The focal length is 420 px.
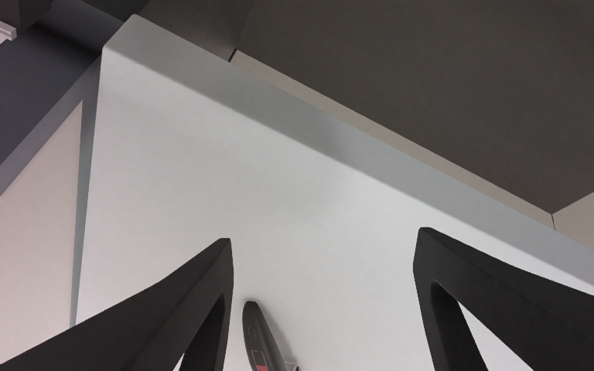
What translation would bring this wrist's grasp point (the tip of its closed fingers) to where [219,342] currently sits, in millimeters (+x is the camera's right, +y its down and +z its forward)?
(-25, 18, -17)

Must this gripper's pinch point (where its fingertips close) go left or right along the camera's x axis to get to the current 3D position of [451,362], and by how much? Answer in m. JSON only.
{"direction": "right", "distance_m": 0.026}

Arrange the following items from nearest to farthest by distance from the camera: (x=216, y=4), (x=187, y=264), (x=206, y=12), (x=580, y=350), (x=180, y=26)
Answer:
(x=580, y=350) < (x=187, y=264) < (x=180, y=26) < (x=206, y=12) < (x=216, y=4)

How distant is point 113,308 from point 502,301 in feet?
0.20

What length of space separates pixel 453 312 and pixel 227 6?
47.9 cm

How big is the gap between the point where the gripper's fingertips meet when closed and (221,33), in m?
0.52

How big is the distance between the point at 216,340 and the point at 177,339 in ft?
0.10

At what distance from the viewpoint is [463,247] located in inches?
3.45

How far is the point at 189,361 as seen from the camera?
0.09 meters

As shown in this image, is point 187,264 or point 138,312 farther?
point 187,264

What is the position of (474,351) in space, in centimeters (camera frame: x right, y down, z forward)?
(3.8, 3.6, 9.1)

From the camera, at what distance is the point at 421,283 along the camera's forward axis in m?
0.11

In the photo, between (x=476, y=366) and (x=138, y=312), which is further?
(x=476, y=366)

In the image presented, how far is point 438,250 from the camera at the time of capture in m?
0.09

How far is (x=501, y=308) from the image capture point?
67 millimetres

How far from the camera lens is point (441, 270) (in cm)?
9.2

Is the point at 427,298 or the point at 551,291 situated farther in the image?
the point at 427,298

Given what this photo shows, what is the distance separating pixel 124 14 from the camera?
186mm

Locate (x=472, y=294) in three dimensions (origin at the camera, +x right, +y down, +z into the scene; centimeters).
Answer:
(3.2, 2.0, 7.7)

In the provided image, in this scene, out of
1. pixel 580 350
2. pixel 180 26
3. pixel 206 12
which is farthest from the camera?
pixel 206 12

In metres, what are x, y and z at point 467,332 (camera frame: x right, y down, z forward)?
(0.038, 0.033, 0.093)

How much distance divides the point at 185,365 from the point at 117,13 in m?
0.16

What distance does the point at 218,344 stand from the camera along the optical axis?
95 millimetres

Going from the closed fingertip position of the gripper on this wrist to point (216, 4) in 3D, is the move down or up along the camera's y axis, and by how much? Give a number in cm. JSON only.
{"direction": "up", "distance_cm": 19.5}

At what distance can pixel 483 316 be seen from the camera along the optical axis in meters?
0.07
